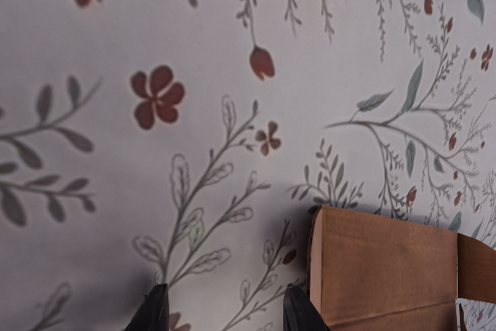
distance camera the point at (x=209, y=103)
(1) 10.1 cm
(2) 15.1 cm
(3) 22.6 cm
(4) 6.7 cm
(1) 10.1 cm
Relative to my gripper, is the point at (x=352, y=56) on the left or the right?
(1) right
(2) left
(1) right
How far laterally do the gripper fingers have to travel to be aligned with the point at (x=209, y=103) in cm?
0.6 cm to the left
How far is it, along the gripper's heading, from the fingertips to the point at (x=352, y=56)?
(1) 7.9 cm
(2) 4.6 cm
(1) 7.9 cm
